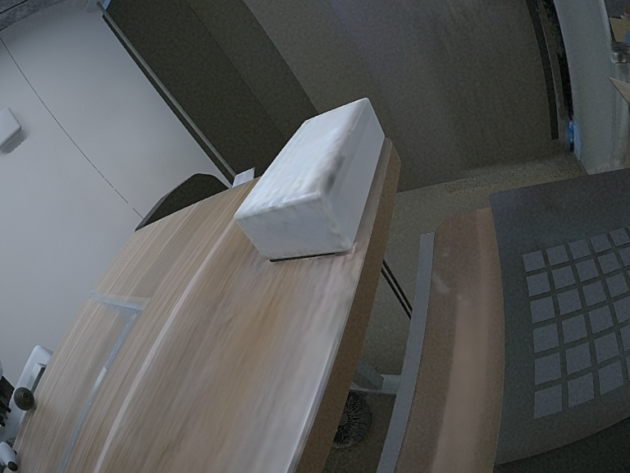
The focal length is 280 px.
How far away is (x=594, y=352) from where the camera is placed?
0.090 meters

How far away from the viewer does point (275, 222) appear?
0.550ft

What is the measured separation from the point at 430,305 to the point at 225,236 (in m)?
0.209

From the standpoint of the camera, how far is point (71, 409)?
0.213 metres

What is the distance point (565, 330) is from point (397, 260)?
3.970 ft

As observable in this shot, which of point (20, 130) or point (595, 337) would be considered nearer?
point (595, 337)

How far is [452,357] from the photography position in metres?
0.160

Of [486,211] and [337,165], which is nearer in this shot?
[337,165]

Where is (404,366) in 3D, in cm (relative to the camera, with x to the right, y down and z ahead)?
(6.3, 9.1, 17.7)

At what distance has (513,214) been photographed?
0.185 meters

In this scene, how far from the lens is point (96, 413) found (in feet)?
0.599

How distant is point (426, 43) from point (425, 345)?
1286 millimetres

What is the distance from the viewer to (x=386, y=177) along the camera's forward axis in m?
0.211

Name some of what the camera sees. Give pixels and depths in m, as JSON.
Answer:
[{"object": "white box", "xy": [344, 155], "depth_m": 0.170}]

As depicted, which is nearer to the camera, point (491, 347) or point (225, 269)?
point (491, 347)

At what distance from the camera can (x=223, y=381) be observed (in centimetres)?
14.4

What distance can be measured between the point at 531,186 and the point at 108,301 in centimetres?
59.7

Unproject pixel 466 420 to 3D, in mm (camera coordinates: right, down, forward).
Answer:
(90, 109, 126)
